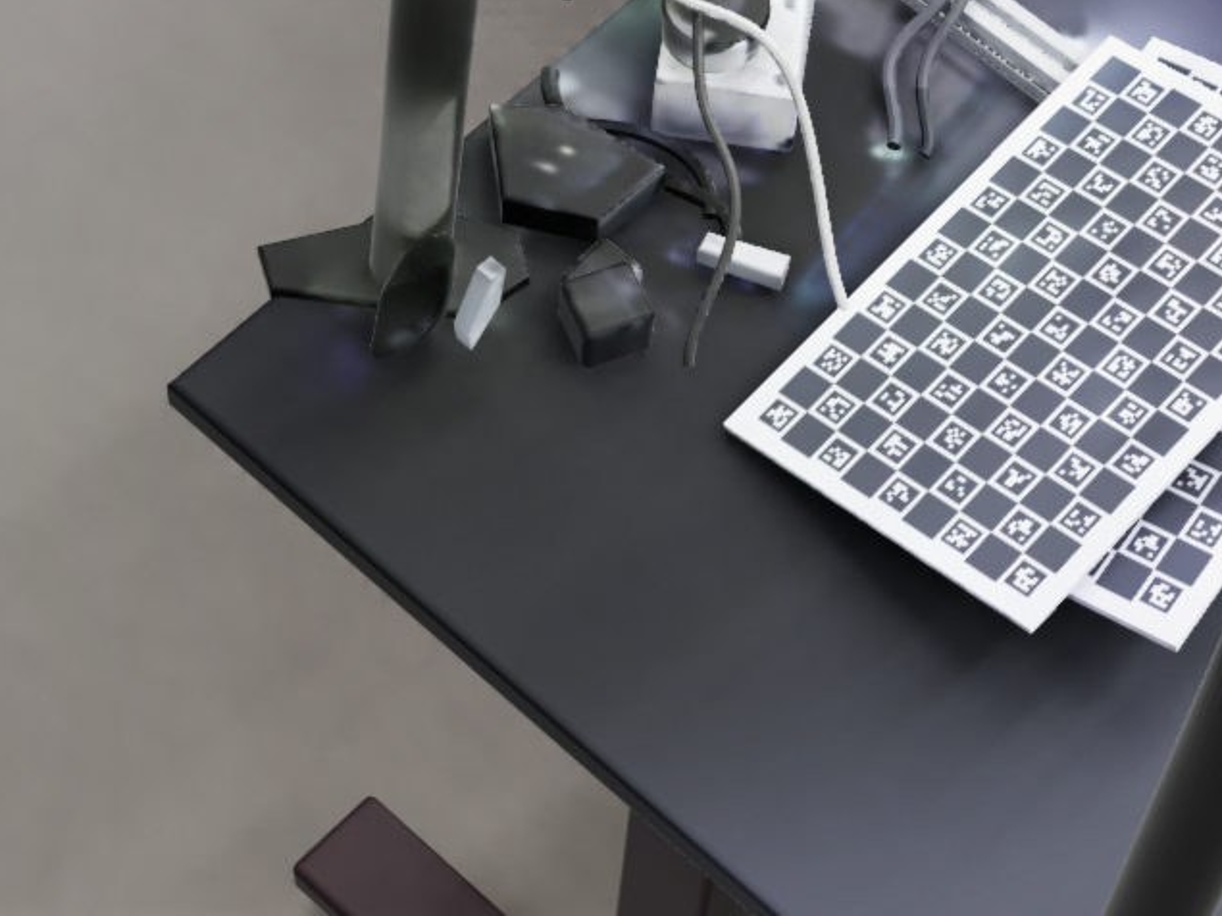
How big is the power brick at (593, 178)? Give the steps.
True size ≈ 8.8 cm
Edge pixels: (492, 156), (659, 193)
Apparent size = √((659 - 492)² + (193 - 156)²) = 171 px
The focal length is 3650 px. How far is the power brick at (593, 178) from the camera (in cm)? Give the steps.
Distance = focal length · true size / apparent size = 3650 · 8.8 / 171 = 187.8 cm
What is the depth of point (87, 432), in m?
2.691
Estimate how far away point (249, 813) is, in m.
2.546
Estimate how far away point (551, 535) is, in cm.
176.6
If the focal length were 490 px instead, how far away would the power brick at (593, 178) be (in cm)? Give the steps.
Distance = focal length · true size / apparent size = 490 · 8.8 / 171 = 25.2 cm
